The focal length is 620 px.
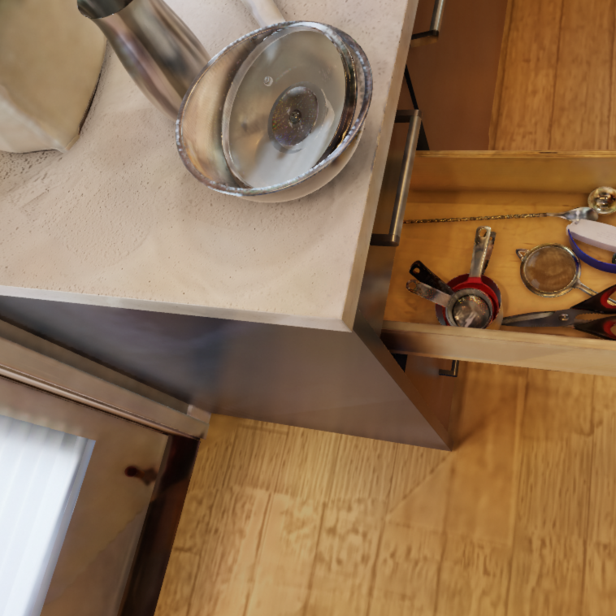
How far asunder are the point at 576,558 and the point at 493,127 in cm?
106.2

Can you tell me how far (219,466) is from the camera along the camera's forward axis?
1546 millimetres

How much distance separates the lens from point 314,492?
144.5 centimetres

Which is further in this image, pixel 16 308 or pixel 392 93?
pixel 16 308

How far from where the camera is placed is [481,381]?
1.409 m

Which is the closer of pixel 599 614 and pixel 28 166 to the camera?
pixel 28 166

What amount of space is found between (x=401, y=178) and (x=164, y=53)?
0.916 feet

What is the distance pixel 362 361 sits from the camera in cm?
77.4

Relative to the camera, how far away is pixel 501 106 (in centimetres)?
165.4

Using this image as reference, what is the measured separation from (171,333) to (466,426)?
79.5 centimetres

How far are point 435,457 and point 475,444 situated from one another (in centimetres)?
9.2

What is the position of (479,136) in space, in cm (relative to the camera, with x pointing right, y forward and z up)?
(38.2, 136.2, 38.2)

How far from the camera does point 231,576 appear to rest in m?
1.439

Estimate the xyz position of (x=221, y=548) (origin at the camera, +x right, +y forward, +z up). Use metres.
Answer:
(-0.201, 1.471, -0.560)

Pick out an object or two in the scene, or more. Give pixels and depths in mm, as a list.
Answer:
- tall metal container (166, 70): 644 mm
- small strainer (553, 275): 806 mm

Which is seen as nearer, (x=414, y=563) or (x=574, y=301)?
(x=574, y=301)

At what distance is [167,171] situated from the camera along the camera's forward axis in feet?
2.306

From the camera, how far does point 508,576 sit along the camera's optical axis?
1252 mm
